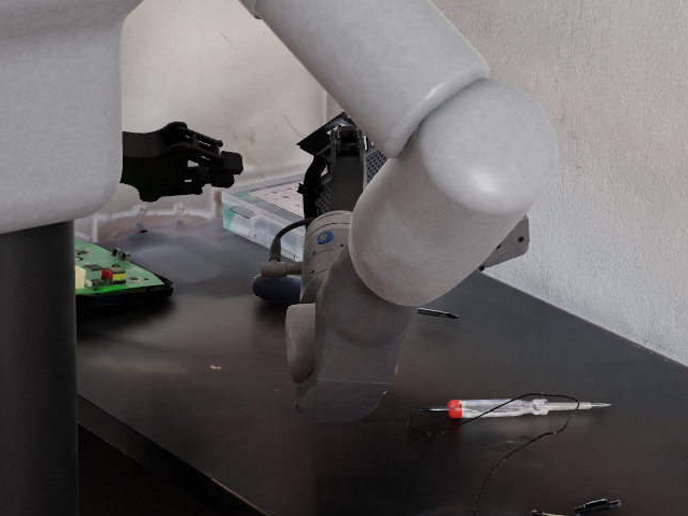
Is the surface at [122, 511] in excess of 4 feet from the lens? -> yes
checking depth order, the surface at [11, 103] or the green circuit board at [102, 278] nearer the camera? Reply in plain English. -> Pretty sure it's the surface at [11, 103].
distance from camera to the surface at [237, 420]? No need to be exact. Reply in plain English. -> Its depth is about 6 feet.
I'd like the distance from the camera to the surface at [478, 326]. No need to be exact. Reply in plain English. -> I'd say 7 feet.
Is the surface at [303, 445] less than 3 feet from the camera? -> no
